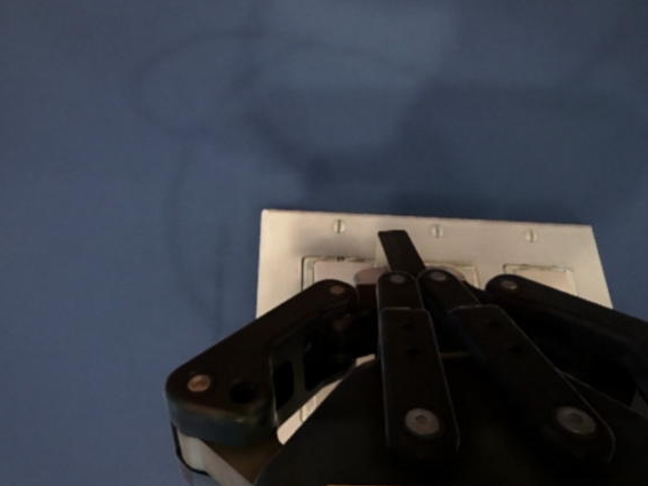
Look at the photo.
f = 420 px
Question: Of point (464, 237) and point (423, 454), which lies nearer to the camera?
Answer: point (423, 454)

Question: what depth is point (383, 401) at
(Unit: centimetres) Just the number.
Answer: 8.4

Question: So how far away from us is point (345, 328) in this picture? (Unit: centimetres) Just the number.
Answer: 11.7

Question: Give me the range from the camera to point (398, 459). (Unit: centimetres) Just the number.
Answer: 7.0

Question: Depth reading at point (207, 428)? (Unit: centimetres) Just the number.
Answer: 8.1

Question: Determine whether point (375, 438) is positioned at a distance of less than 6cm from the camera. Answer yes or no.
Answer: no

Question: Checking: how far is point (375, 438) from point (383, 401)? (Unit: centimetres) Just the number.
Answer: 0.9

